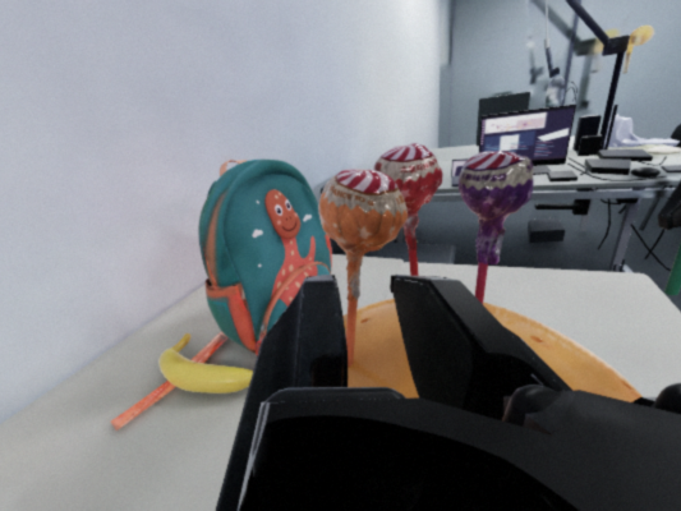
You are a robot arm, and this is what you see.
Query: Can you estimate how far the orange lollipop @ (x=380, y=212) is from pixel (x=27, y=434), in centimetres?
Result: roughly 54.8 cm
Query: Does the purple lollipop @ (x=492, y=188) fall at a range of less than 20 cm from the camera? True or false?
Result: true
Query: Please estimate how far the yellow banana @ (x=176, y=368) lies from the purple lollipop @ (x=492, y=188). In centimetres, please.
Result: roughly 43.0 cm
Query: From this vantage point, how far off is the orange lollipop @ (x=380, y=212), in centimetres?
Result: roughly 8.8 cm
